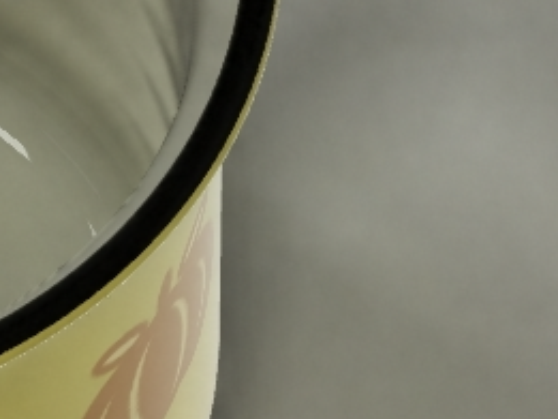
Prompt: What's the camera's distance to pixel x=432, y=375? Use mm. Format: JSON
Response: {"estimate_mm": 593}

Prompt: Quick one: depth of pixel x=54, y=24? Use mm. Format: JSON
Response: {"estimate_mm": 584}

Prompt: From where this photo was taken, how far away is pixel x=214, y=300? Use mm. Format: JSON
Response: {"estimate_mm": 557}

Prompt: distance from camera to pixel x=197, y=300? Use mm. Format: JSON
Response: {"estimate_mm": 543}

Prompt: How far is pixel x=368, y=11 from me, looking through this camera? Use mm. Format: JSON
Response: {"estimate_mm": 614}

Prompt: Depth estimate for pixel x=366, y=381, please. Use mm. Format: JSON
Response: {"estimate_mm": 593}

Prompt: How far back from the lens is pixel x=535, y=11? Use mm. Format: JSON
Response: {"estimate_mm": 614}

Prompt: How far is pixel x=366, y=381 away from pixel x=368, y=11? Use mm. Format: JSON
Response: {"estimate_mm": 43}

